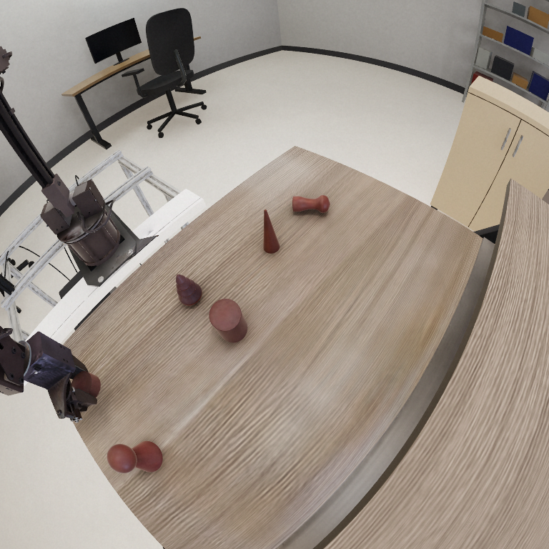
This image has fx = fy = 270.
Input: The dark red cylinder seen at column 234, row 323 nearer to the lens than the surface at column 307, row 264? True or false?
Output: true
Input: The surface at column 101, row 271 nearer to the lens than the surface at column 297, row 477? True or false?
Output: false
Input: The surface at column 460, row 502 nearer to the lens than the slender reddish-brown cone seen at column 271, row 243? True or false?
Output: true
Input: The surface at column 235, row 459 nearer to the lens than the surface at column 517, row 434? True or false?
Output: false
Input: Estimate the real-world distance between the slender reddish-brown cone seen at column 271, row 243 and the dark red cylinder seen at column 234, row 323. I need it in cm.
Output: 13.2 centimeters
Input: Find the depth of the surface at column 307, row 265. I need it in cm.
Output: 37.1 centimeters
